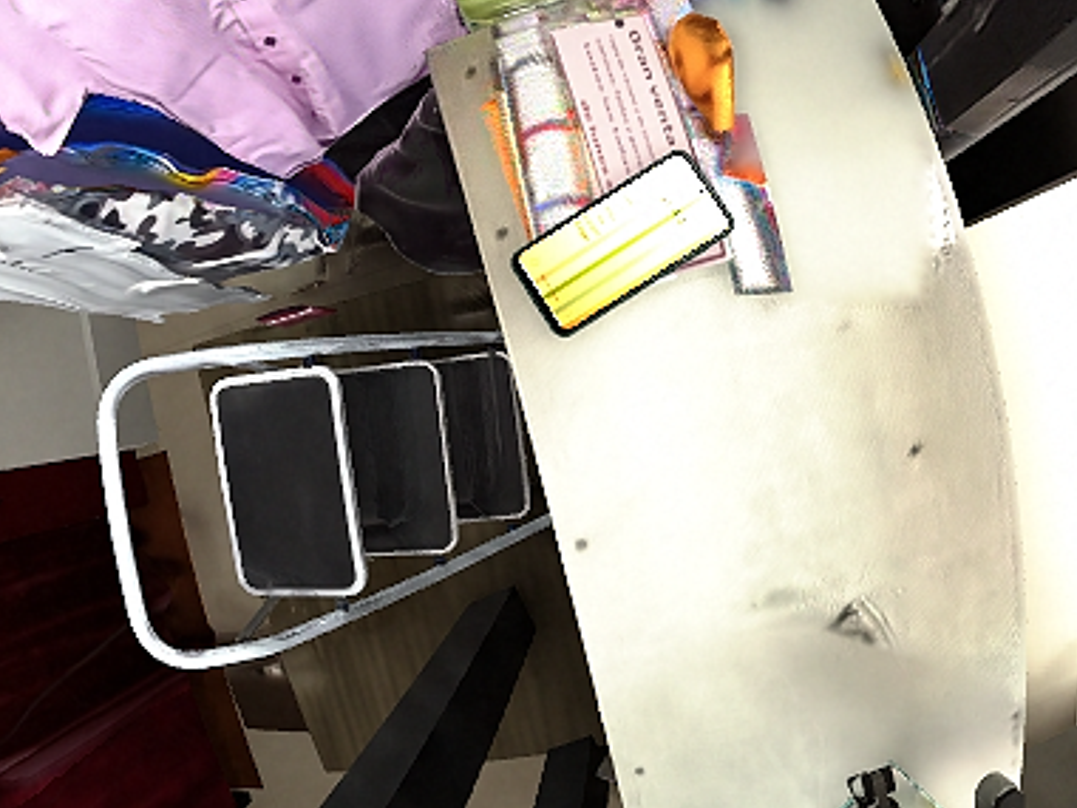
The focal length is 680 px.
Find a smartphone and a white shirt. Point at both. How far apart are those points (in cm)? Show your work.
Smartphone: pixel (650, 219), depth ≈ 50.3 cm
White shirt: pixel (4, 245), depth ≈ 65.2 cm
Offset across the image ≈ 69.1 cm
Depth offset = 65.2 - 50.3 = 14.9 cm
Straight-line distance = sqrt(offset across the image^2 + depth offset^2) = sqrt(69.1^2 + 14.9^2) = 70.7 cm
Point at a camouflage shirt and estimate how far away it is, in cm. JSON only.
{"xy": [205, 248], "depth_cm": 87.3}
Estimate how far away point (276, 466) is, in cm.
101.4
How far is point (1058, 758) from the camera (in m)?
1.346
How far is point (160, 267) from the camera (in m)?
0.851
